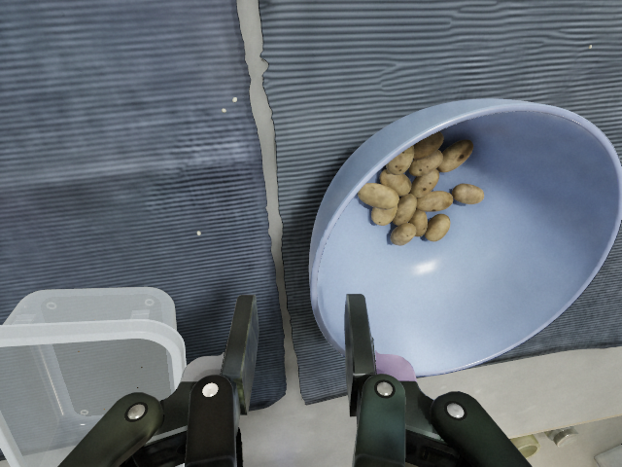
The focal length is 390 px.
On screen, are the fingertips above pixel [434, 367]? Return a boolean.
true
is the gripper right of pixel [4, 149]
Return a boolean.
true
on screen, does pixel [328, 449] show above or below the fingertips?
below
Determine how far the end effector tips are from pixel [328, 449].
11.8 in
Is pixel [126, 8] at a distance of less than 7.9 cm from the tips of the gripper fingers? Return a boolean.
false
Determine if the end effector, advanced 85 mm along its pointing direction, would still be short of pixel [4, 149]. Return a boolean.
false
